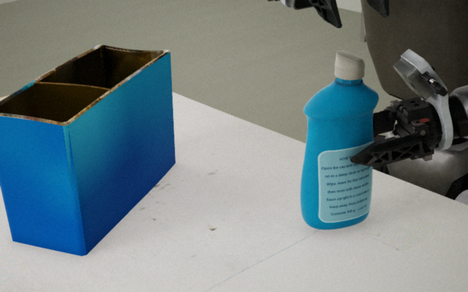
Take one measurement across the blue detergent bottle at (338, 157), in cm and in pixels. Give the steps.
True size ≈ 17.4 cm
Opposite edges: (335, 229), (342, 79)
Size in pixels = √((342 - 335)² + (229 - 79)²) = 150 px
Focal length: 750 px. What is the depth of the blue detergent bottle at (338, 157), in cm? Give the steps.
Depth = focal length · true size / size in pixels = 750 · 17.4 / 150 = 87.0 cm
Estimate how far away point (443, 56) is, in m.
0.93
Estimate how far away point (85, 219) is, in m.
0.82
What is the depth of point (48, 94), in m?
0.88
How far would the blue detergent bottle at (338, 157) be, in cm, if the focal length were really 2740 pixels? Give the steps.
Depth = focal length · true size / size in pixels = 2740 · 17.4 / 150 = 317.8 cm
